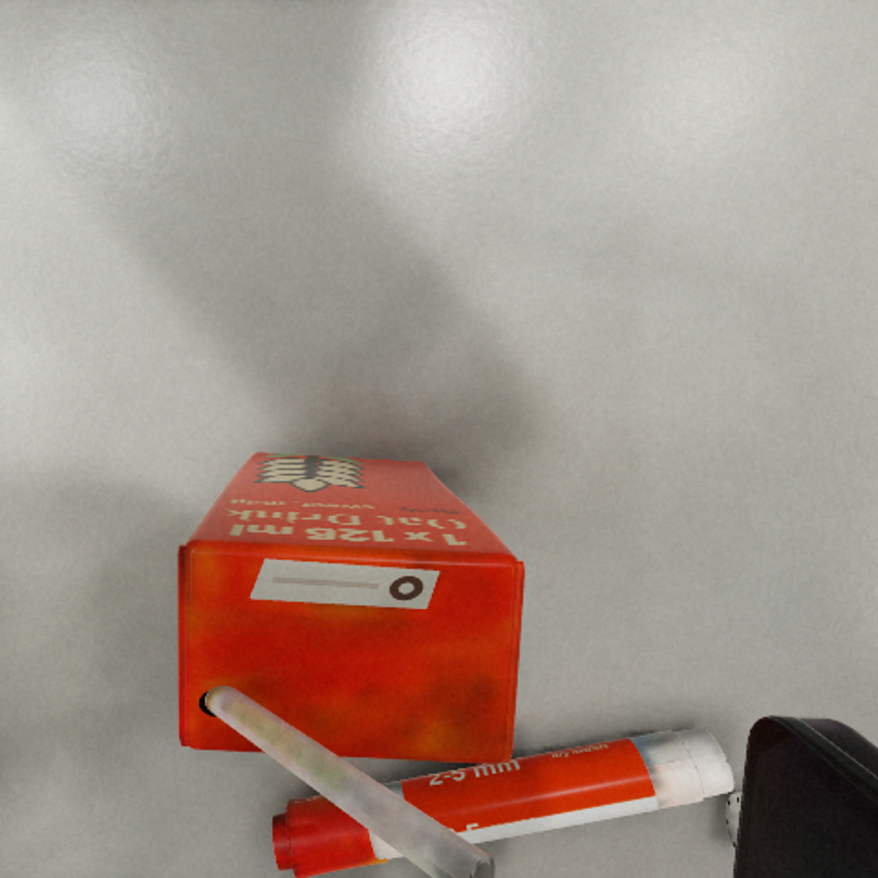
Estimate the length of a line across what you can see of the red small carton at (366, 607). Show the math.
Physical size ≈ 4.9 cm
Opposite edges: (177, 598), (522, 615)
Size in pixels = √((522 - 177)² + (615 - 598)²) = 345 px
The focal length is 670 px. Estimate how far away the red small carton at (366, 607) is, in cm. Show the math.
Depth = focal length × physical size / size in pixels = 670 × 4.9 / 345 = 9.5 cm
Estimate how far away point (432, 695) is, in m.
0.096
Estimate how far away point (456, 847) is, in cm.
6.2
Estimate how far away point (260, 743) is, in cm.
8.5
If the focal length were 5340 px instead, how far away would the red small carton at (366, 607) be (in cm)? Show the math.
Depth = focal length × physical size / size in pixels = 5340 × 4.9 / 345 = 75.8 cm
